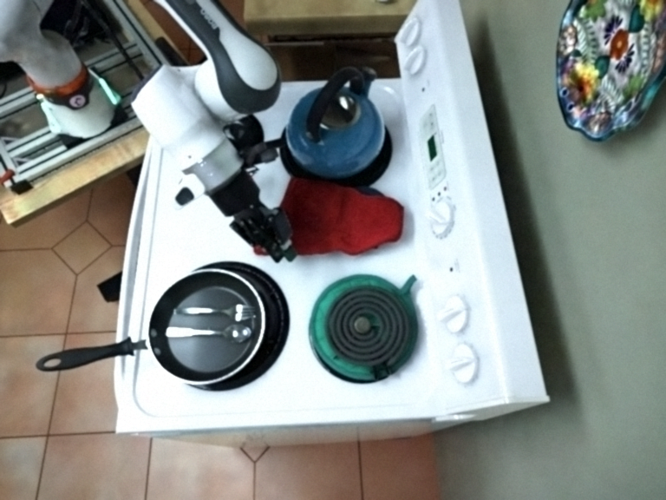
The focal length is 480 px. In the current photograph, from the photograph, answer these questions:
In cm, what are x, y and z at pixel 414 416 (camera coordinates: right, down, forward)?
(13.9, 28.4, 81.4)

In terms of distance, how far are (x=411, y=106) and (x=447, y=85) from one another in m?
0.118

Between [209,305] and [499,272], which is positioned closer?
[499,272]

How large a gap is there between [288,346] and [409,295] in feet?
0.799

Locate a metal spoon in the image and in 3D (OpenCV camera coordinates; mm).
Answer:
(243, 334), at (-161, 152, 854)

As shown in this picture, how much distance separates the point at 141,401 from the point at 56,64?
0.731m

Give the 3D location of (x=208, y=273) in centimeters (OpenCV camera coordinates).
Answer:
(-22.9, 4.2, 87.8)

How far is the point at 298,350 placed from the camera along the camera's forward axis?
2.834ft

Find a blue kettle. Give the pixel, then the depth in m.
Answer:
(355, 141), 0.922 m

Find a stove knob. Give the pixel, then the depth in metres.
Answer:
(449, 317), 0.695 metres

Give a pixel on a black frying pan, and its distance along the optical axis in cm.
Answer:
(199, 358), 84.3 cm

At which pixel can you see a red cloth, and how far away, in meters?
[328, 223], 0.944 meters

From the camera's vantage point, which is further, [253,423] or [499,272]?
[253,423]

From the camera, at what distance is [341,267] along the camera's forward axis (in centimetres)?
93.0

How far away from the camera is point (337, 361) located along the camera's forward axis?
839mm

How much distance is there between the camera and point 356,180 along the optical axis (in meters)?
1.024

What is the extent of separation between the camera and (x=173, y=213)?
3.204ft

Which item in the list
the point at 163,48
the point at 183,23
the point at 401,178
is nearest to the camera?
the point at 183,23

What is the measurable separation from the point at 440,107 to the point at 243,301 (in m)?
0.494

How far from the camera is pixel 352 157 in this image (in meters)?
0.932

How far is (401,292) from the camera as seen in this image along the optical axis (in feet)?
2.908

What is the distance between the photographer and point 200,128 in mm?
694
